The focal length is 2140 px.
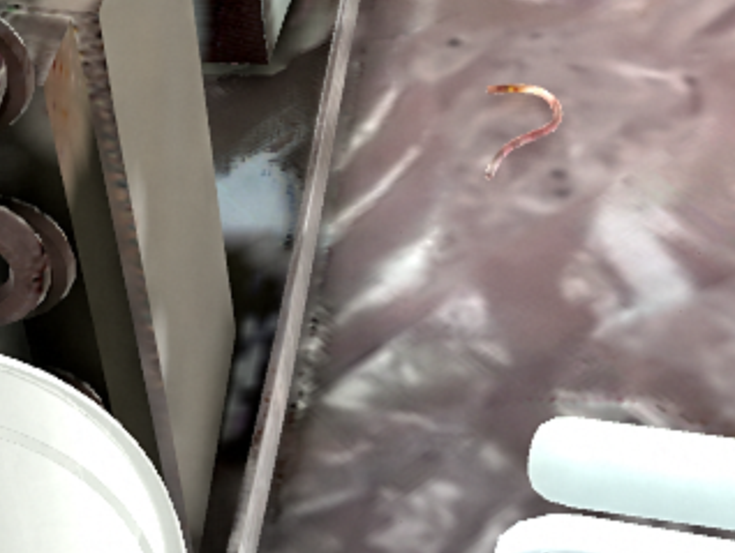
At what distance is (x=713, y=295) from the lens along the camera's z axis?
1.736ft

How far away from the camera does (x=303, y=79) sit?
1.947ft

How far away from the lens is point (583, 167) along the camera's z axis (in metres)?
0.567

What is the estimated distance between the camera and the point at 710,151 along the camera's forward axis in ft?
1.865

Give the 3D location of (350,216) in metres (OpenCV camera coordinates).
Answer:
(-0.005, -0.016, 0.559)

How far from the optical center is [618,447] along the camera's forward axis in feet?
1.433

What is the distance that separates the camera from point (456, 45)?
1.999 feet

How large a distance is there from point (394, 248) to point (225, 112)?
70 mm

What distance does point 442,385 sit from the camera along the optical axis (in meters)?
0.513

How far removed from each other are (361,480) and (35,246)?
0.157 m

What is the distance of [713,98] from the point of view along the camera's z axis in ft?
1.917

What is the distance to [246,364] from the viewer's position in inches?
20.24

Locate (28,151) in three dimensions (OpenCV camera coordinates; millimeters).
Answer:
(-58, -21, 362)

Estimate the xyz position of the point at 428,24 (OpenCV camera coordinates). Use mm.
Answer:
(17, -72, 617)

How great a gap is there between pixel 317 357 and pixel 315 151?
0.059 m
